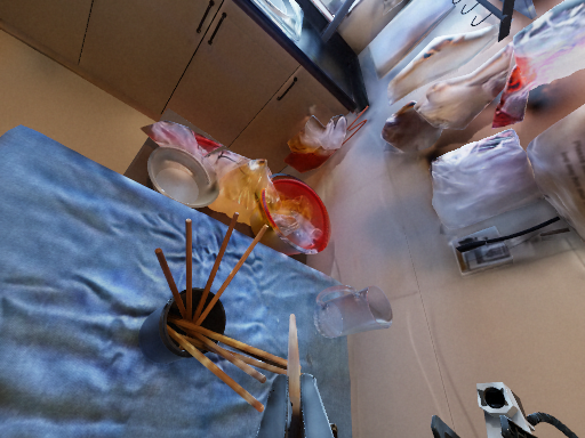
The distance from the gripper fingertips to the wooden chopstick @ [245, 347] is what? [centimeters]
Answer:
22.6cm
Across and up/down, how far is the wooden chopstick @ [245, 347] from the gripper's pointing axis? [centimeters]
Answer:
left by 5.4cm, down by 16.5cm
